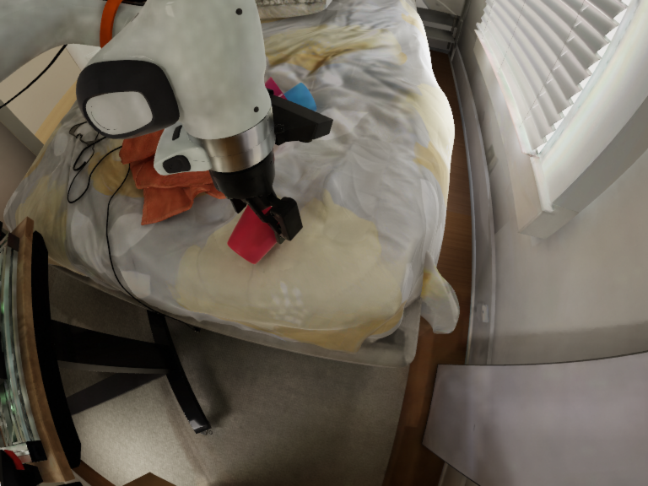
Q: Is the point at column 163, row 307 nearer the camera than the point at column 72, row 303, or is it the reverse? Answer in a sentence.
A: That would be the point at column 163, row 307.
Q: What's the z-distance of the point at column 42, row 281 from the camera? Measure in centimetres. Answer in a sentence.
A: The camera is 42 cm from the point at column 42, row 281.
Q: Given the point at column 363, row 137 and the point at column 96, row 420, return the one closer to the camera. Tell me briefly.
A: The point at column 363, row 137, it seems.
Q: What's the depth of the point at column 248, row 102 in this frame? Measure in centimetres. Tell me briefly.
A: Maybe 20 cm.
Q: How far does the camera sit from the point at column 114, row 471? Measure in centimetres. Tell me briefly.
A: Looks like 75 cm.
